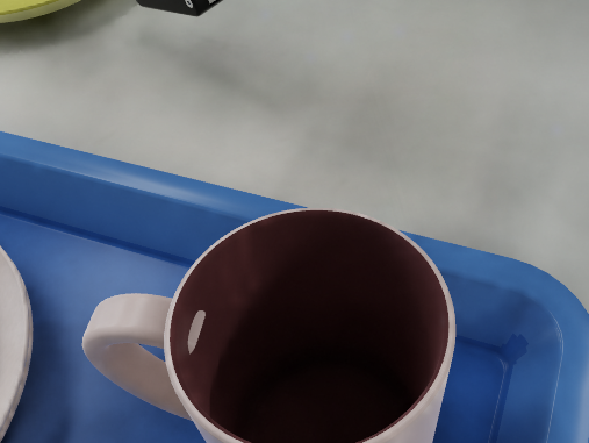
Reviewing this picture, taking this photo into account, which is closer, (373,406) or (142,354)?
(142,354)

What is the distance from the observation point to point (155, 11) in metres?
0.453

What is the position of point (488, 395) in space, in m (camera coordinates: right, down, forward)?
(0.078, 0.070, 0.257)

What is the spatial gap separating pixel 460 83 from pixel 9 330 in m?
0.268

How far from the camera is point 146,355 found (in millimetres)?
230

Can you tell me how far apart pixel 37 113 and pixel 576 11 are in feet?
1.100

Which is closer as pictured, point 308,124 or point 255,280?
point 255,280

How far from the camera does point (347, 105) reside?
0.377m

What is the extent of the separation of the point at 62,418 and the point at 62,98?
0.207 m

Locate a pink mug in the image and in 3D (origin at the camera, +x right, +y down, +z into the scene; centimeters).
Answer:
(295, 361), at (0.1, 5.7, 26.5)

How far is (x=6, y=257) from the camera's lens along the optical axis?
0.295 m

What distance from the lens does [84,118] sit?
391 mm

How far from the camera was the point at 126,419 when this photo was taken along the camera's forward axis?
26.8cm

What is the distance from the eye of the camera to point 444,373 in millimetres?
164

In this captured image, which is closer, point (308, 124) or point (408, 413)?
point (408, 413)

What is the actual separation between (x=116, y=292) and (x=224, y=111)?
0.129m

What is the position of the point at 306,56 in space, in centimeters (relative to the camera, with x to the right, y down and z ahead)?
(0.7, -10.1, 40.8)

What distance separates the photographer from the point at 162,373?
23.3 cm
